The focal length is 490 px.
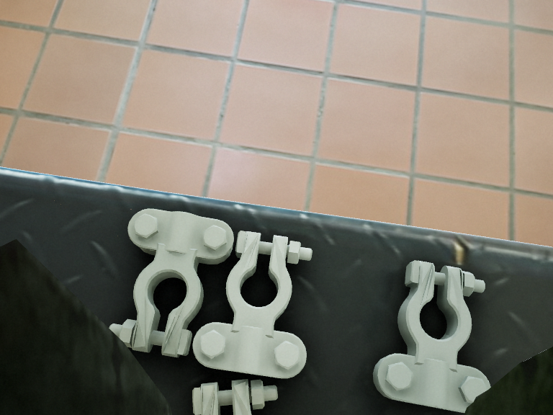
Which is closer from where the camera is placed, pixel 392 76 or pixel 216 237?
pixel 216 237

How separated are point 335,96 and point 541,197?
24.74 inches

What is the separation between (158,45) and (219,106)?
10.82 inches

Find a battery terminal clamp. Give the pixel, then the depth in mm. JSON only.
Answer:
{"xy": [168, 243], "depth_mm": 216}

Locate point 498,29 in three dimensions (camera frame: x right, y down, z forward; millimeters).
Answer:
(682, -545, 1504)

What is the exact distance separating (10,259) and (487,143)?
1485 mm

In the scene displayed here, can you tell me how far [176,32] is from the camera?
1452 millimetres

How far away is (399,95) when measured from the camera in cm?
141.3

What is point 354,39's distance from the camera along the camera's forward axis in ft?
4.823

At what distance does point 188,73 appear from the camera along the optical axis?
1408 mm

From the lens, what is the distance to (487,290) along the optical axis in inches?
9.12

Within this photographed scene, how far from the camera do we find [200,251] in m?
0.217

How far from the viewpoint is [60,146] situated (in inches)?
51.86

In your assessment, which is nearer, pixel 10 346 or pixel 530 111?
pixel 10 346

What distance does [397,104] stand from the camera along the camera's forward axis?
1.403 meters

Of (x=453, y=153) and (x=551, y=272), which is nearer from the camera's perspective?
(x=551, y=272)

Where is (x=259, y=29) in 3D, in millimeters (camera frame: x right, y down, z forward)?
(-51, -534, 1468)

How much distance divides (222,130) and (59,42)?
55.7cm
